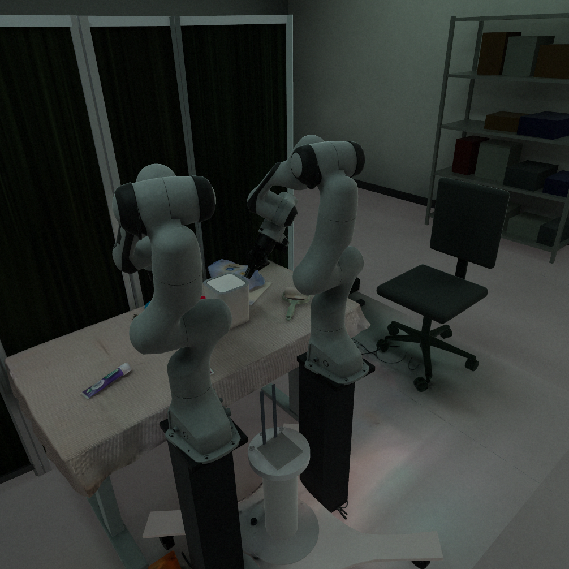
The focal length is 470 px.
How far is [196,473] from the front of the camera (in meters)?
1.33

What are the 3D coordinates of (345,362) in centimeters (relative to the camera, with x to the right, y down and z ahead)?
(19.3, 24.7, 148.2)

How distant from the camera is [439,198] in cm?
262.9

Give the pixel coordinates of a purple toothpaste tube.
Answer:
(99, 386)

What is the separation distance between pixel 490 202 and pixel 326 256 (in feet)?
4.76

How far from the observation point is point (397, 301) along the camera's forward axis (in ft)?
8.23

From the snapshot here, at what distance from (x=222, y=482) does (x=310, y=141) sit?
1.05m

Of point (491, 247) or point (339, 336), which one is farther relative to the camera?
point (491, 247)

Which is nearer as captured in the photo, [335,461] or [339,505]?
[335,461]

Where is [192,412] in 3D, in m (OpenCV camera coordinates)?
(-0.244, 0.337, 1.242)

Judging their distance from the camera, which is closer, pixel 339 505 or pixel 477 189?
pixel 339 505

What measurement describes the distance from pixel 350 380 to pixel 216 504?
0.56m

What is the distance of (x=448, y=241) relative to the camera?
8.768 ft

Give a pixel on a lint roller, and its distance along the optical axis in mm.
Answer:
[289, 291], 1971 mm

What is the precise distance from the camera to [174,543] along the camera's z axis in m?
1.76

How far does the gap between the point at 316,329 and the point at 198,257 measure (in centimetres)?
60.3

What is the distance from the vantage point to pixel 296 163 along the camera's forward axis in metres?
1.28

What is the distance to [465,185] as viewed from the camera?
2.49m

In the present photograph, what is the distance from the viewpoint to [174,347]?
3.787 ft
